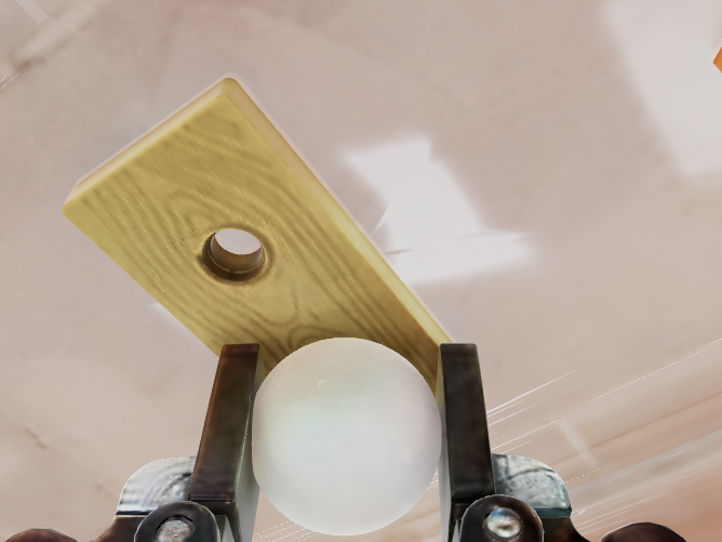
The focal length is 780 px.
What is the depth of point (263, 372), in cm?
15.1
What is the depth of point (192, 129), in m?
0.128
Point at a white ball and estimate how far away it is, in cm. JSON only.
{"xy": [320, 444], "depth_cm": 12.7}
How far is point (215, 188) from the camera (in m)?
0.135
